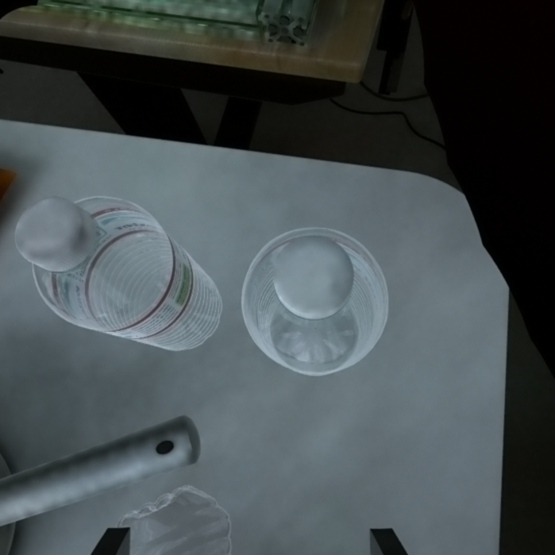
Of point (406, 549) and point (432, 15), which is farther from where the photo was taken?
point (406, 549)

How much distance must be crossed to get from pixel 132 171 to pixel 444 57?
1.314 ft

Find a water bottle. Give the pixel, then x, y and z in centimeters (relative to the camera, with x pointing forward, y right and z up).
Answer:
(135,260), at (19.0, -6.1, 0.7)

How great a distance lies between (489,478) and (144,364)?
0.246 meters

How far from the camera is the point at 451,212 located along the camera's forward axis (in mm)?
356

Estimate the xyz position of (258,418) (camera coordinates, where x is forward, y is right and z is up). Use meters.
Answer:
(0.334, -0.015, -0.098)

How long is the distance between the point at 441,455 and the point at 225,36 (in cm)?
37.2

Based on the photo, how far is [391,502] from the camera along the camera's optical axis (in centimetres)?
31.8

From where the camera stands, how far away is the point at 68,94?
128.1 cm

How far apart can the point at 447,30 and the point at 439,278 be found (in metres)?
0.350

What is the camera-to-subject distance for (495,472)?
1.044 feet

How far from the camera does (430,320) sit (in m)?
0.341

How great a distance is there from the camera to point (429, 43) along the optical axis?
1.5 cm

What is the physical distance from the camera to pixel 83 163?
38.9 centimetres

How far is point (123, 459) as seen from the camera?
0.234 metres

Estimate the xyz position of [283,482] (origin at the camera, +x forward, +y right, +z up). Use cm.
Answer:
(32.5, 0.3, -13.6)

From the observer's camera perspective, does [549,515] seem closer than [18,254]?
No
